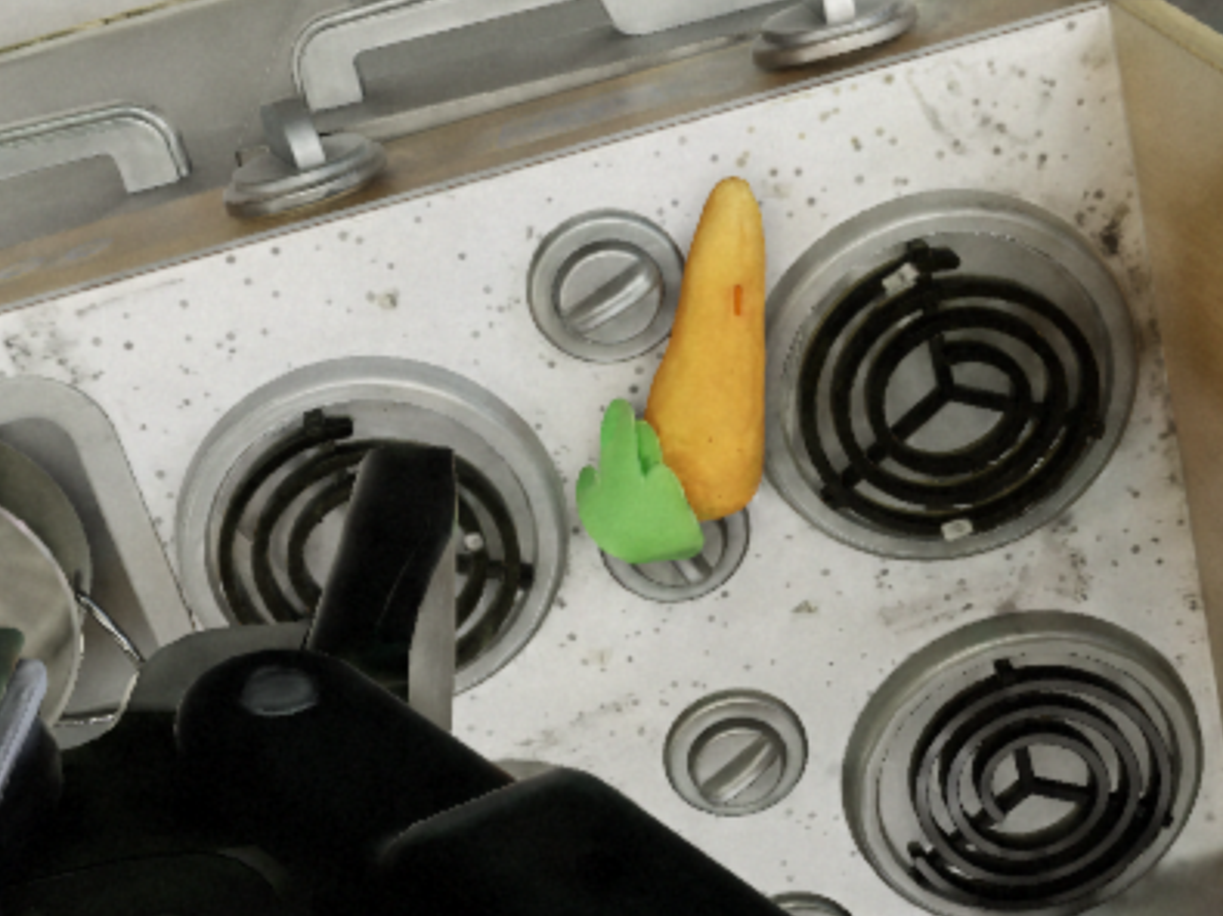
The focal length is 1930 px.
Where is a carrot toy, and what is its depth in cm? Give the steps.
Location: (639, 478)
Edges: (629, 562), (767, 267)
Apparent size = √((767 - 629)² + (562 - 267)²) = 326 px
Actual size ≈ 11.0 cm
Depth = focal length × actual size / apparent size = 1930 × 11.0 / 326 = 65.1 cm
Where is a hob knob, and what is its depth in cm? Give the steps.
Location: (753, 759)
Edges: (688, 762), (786, 762)
Apparent size = 786 - 688 = 98 px
Actual size ≈ 3.6 cm
Depth = focal length × actual size / apparent size = 1930 × 3.6 / 98 = 70.9 cm
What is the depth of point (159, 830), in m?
0.110
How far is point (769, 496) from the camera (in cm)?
67.5
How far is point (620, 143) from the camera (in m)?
0.623
